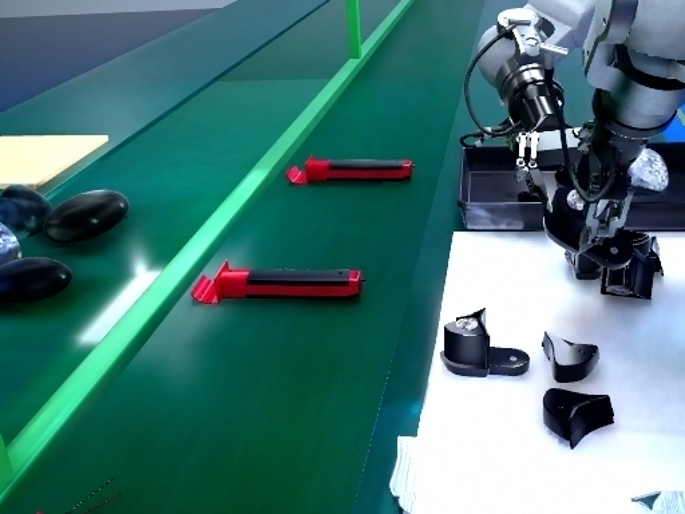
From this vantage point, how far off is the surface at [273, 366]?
1006 mm

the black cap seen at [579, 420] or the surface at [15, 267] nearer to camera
the black cap seen at [579, 420]

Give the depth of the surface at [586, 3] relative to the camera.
1001 mm

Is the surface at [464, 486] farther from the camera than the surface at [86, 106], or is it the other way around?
the surface at [86, 106]

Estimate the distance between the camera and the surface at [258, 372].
994 mm

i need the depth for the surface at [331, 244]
1330 mm

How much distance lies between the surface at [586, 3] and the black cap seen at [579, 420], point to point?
541 mm

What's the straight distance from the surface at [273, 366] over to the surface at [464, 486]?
334 mm

